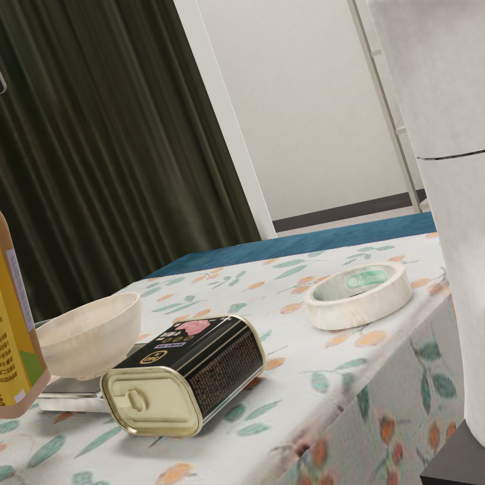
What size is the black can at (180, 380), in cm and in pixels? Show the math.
Real size ≈ 12.9 cm
Edge pixels: (118, 425), (255, 329)
Size in the image = √((255 - 118)² + (425 - 329)²) = 167 px
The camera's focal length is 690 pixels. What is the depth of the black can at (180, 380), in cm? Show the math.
Distance from the camera = focal length · real size / size in the image = 690 · 12.9 / 167 = 53.3 cm
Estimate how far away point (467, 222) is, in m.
0.284
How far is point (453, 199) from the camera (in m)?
0.286
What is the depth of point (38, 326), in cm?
87.7
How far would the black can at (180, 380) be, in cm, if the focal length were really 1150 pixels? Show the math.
Distance from the camera = focal length · real size / size in the image = 1150 · 12.9 / 167 = 88.8 cm
